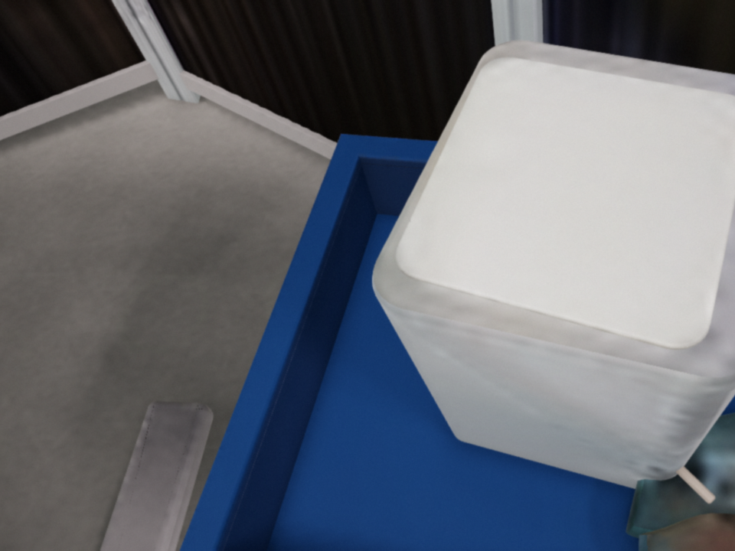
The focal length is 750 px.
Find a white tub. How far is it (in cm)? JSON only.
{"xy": [605, 246], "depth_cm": 24.9}
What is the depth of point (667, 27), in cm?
51.7
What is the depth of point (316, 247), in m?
0.401
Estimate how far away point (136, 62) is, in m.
1.091
